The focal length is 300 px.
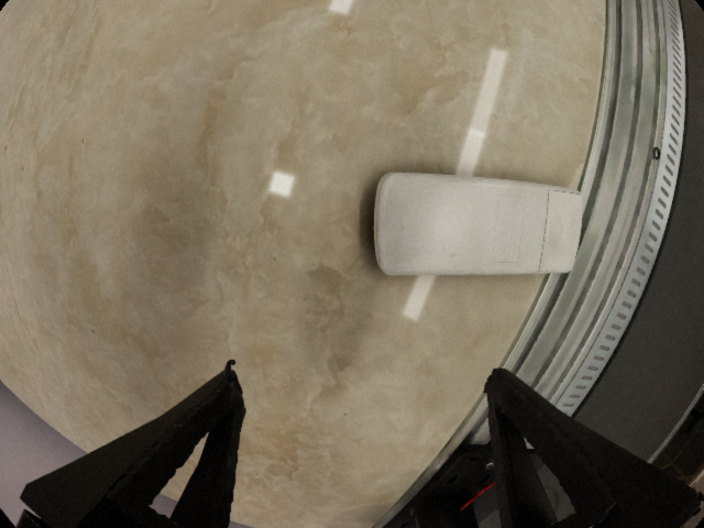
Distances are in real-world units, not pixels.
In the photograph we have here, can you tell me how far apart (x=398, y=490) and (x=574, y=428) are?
27.0cm

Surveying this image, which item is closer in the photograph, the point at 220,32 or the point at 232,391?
the point at 232,391

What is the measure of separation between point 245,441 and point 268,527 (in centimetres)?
20.2

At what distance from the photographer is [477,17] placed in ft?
0.416

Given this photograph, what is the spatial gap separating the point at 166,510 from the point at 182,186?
0.471m

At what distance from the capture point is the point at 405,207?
0.469ft

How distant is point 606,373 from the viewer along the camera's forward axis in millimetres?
201

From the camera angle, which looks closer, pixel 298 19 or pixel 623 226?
pixel 298 19

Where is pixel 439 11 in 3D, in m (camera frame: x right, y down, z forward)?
(0.052, -0.149, 0.127)

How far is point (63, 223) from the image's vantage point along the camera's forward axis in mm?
159

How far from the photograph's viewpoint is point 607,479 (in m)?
0.032

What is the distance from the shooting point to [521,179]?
157 millimetres

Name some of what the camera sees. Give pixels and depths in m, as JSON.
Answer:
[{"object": "white remote control", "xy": [480, 212], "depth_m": 0.144}, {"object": "battery cover", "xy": [567, 208], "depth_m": 0.142}]

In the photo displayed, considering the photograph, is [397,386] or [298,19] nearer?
[298,19]

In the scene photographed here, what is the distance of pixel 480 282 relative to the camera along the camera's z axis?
0.576 feet

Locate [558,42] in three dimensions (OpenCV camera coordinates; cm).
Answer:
(14.0, -15.0, 12.8)

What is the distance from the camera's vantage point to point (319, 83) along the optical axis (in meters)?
0.141

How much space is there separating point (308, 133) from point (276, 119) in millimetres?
20
